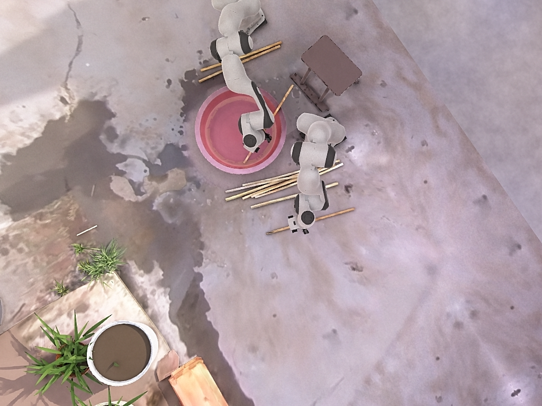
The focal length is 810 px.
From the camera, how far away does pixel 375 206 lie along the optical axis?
4.505 metres

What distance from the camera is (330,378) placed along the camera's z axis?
4410 millimetres

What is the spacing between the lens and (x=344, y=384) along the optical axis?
4407 mm

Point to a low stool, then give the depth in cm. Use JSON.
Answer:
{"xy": [339, 75], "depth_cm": 434.8}

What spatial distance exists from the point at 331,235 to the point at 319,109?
2.328ft

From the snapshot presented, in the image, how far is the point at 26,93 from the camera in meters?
4.563

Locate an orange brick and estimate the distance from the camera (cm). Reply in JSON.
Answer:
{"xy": [184, 380], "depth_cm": 431.5}

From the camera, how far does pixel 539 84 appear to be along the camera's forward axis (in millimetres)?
4584

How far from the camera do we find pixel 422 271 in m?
4.470

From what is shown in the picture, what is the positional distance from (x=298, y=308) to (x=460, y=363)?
93.1 cm

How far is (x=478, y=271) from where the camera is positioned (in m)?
4.471

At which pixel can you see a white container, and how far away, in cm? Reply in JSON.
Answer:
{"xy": [114, 338], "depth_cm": 405.0}

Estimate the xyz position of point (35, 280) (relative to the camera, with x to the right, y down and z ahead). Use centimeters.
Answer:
(-129.2, 42.5, 445.7)

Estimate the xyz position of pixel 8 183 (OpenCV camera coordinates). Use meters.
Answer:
(-1.454, -0.107, 4.511)

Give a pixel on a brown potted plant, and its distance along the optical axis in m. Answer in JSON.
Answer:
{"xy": [72, 359], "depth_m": 4.048}

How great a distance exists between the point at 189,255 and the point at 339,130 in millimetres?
1083

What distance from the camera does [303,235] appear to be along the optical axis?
4.488 metres

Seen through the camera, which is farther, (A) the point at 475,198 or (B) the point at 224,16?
(A) the point at 475,198

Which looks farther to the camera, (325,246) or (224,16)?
(325,246)

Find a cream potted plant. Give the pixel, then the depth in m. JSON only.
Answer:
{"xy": [123, 403], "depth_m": 4.240}

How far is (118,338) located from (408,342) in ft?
5.113

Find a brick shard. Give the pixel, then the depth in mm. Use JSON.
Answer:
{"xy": [166, 364], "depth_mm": 4353}
